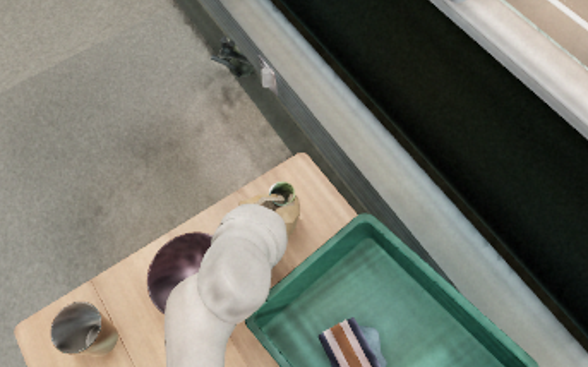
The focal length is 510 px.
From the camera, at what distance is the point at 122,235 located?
1412 millimetres

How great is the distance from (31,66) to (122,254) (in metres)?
0.79

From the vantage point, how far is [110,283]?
34.74 inches

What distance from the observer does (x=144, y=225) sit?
142.2 cm

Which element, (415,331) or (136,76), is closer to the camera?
(415,331)

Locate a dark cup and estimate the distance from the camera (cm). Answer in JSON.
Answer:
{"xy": [74, 321], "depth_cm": 80.1}

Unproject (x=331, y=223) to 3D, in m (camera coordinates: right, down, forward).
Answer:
(0.066, 0.070, 0.906)

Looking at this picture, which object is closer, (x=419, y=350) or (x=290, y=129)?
(x=419, y=350)

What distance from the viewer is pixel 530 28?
579 millimetres

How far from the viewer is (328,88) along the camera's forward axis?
42.06 inches

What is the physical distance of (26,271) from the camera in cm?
138.3

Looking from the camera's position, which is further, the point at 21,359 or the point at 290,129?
the point at 290,129

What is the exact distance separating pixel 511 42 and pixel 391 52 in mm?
328

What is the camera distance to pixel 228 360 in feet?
2.67

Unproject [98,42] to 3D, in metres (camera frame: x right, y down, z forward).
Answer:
(-0.666, -0.482, 1.734)

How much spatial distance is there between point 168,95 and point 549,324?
123.0cm

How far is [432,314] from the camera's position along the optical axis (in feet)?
2.70

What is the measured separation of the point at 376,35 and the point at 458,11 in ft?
1.02
